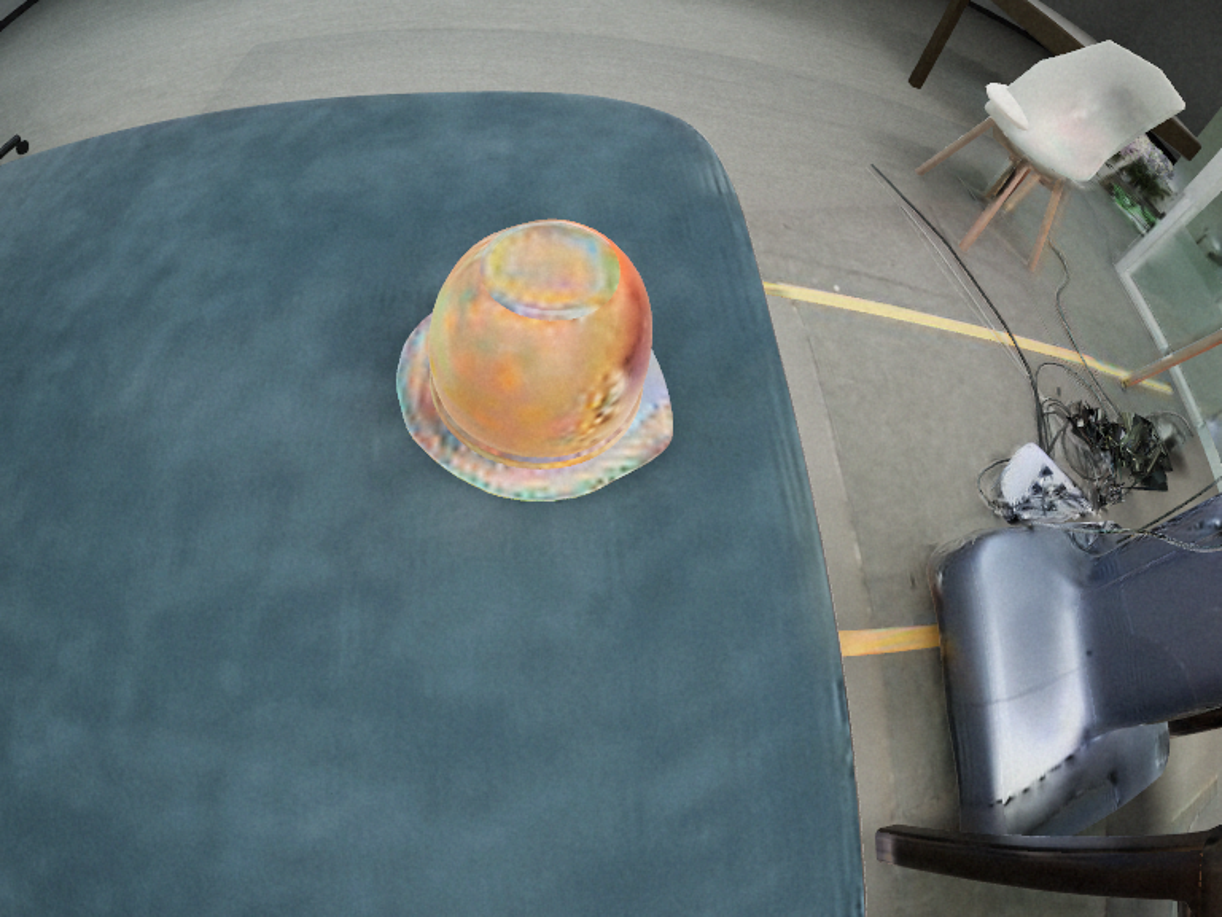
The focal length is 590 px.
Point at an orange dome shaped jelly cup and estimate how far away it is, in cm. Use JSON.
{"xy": [572, 336], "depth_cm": 14.7}
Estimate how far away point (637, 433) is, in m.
0.194
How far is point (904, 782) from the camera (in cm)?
84.5
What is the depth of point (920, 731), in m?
0.892
